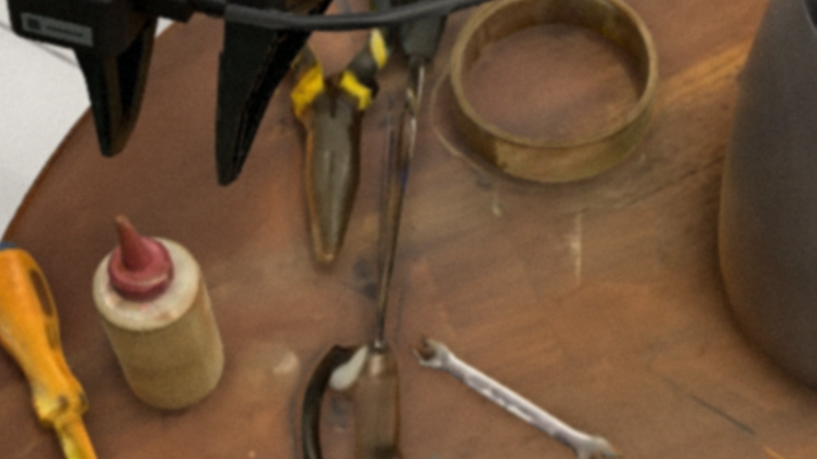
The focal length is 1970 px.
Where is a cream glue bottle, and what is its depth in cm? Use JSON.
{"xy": [175, 350], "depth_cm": 77.3}
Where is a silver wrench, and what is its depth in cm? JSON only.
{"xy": [550, 426], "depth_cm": 79.9}
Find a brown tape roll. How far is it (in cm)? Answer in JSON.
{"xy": [546, 164], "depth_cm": 83.4}
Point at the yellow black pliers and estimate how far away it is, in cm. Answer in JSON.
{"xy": [325, 101], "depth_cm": 86.1}
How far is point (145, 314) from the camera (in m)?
0.752
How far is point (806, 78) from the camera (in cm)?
67.9
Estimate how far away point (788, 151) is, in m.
0.701
